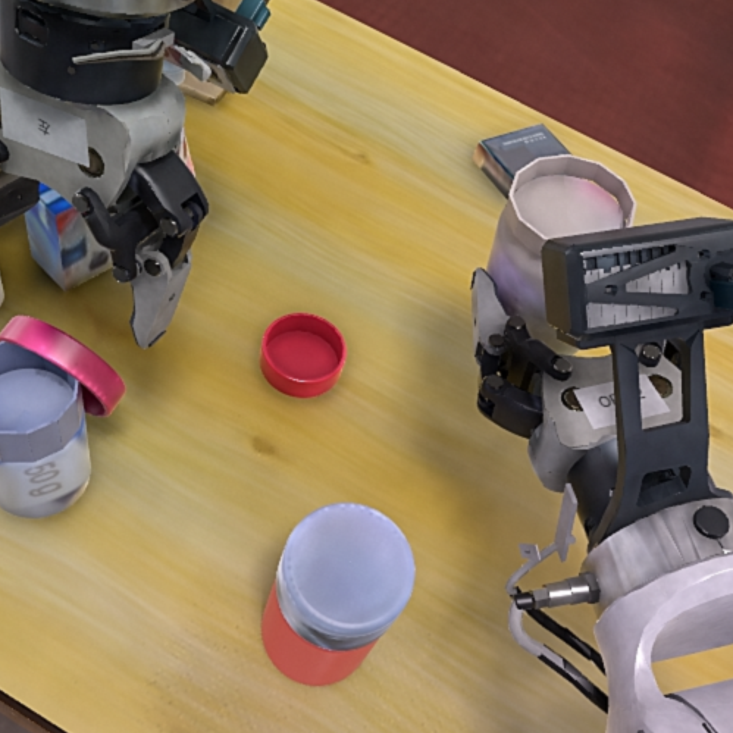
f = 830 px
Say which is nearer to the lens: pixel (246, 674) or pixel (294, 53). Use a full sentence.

In this photo, of pixel (246, 674) and pixel (294, 53), the one closer to the camera is pixel (246, 674).

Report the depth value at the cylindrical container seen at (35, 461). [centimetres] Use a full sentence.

Relative to the camera, the cylindrical container seen at (35, 461) sits at a depth of 39.7 cm.

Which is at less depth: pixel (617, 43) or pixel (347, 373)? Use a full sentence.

Pixel (617, 43) and pixel (347, 373) differ in depth, and the closer of them is pixel (347, 373).

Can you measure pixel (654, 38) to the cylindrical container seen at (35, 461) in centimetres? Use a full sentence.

The real-world distance between pixel (654, 38) and the cylindrical container seen at (35, 461) is approximately 119.9 cm.

